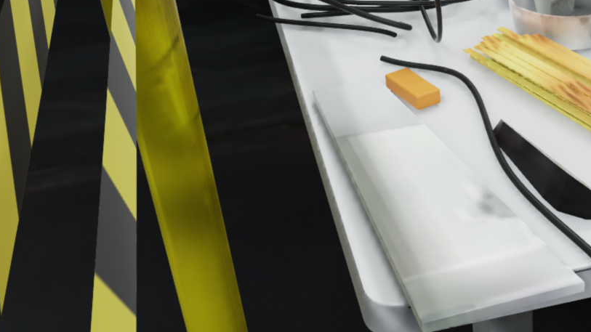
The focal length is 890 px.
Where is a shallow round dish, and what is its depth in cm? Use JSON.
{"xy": [579, 9], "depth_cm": 84.7}
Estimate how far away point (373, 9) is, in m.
0.87
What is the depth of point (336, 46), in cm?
83.8
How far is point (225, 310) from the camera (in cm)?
91.1
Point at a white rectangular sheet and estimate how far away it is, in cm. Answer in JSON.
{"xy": [451, 219], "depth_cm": 56.1}
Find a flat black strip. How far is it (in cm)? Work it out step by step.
Location: (579, 200)
Opposite edges: (540, 194), (562, 165)
Size in pixels = √((562 - 540)² + (194 - 165)²) = 36 px
Physical size ≈ 2.4 cm
Distance from the camera = focal length · physical size / size in pixels = 890 · 2.4 / 36 = 59.3 cm
